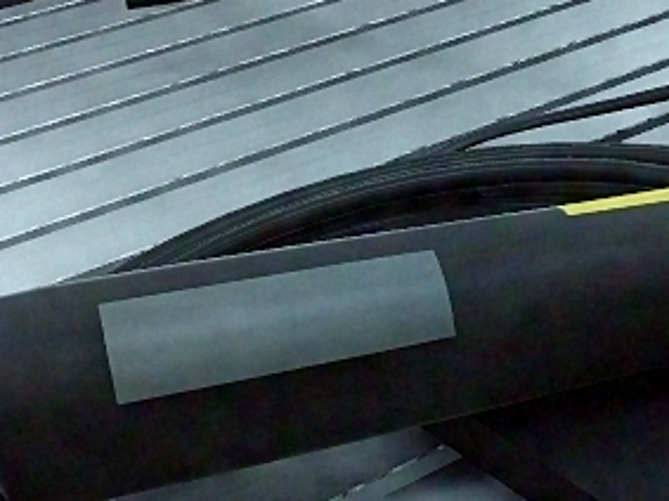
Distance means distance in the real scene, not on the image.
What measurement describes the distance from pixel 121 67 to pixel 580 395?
0.26m

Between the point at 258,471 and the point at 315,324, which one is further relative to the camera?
the point at 258,471

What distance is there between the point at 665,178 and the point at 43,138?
19.7 centimetres

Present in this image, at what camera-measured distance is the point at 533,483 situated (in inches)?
12.81

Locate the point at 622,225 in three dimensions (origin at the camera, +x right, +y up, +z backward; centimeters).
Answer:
(5.8, 0.5, -32.9)

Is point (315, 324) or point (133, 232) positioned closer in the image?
point (315, 324)

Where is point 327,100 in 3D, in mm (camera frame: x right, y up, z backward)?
(-2, 46, -515)

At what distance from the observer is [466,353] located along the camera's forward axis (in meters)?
0.32

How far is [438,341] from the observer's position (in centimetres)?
31.5

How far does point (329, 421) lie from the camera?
317 millimetres

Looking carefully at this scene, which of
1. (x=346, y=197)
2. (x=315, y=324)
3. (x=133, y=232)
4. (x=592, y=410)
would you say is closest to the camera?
(x=315, y=324)

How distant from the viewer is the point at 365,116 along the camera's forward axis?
19.88 inches

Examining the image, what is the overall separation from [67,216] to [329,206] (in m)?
0.09

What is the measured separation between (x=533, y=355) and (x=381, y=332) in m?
0.03

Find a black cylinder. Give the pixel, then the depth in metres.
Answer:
[433,298], 0.313 metres

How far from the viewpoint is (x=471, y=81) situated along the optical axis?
525 mm

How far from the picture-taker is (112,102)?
525 millimetres

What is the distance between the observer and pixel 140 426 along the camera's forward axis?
0.31 m
